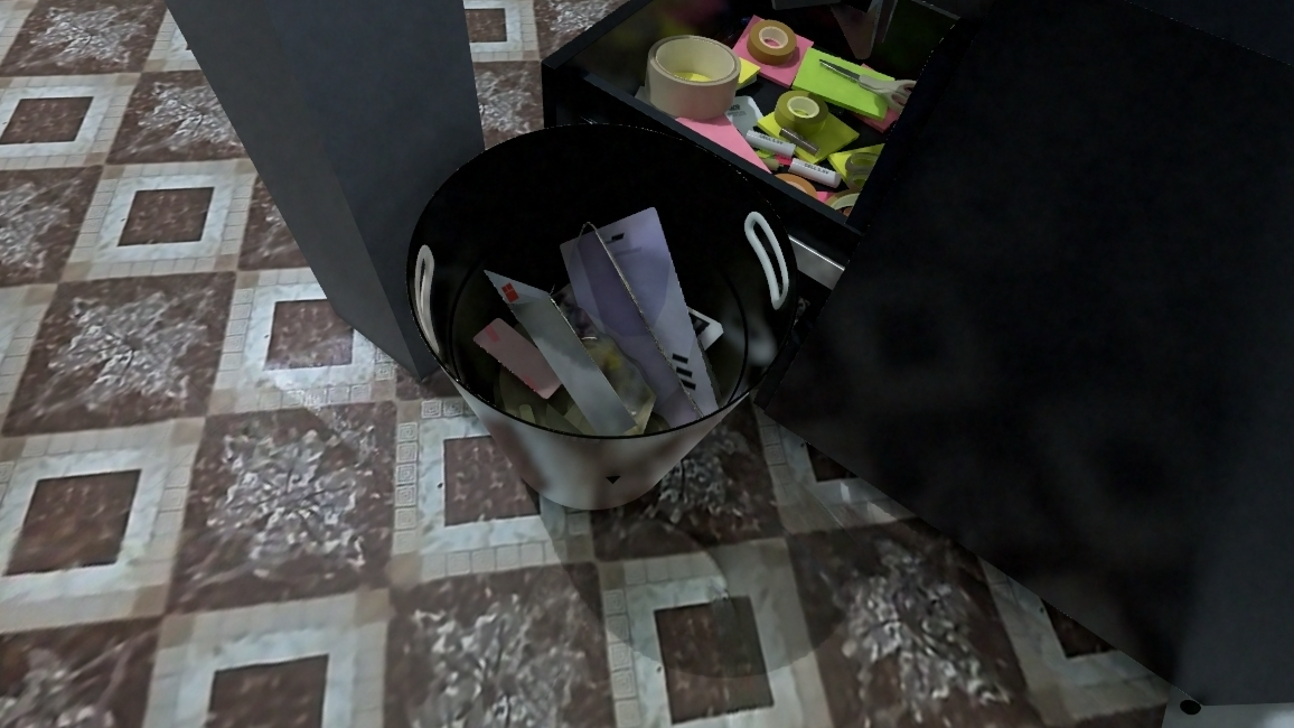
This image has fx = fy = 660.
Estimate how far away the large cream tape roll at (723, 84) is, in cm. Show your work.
True size ≈ 8.9 cm
Edge pixels: (646, 71), (737, 82)
Size in the image = √((737 − 646)² + (82 − 71)²) = 92 px
Depth = focal length × true size / size in the image = 660 × 8.9 / 92 = 63.8 cm
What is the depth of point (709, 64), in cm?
68.5
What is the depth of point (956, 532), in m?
0.632
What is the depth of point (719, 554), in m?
0.657
